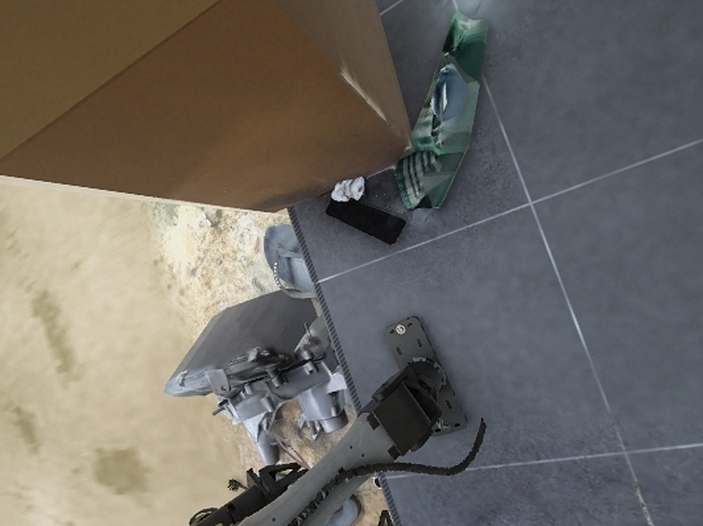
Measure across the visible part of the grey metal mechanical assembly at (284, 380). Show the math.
Physical span: about 40.6 cm
Endpoints: (207, 323), (346, 425)
Span in pixels = sqrt((346 - 207)^2 + (425 - 323)^2) = 172 px
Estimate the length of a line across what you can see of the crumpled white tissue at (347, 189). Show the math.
Physical span: about 5.5 cm
Endpoints: (332, 191), (364, 188)
Span in pixels = sqrt((364 - 332)^2 + (191 - 188)^2) = 32 px
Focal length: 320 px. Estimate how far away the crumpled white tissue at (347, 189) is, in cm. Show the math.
Distance = focal length * physical span / span in pixels = 320 * 5.5 / 32 = 55.0 cm
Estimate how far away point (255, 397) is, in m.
0.618
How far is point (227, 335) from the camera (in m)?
0.665
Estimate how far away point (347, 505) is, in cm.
80.6
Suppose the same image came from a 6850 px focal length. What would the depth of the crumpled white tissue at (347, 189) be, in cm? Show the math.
Distance = focal length * physical span / span in pixels = 6850 * 5.5 / 32 = 1177.3 cm
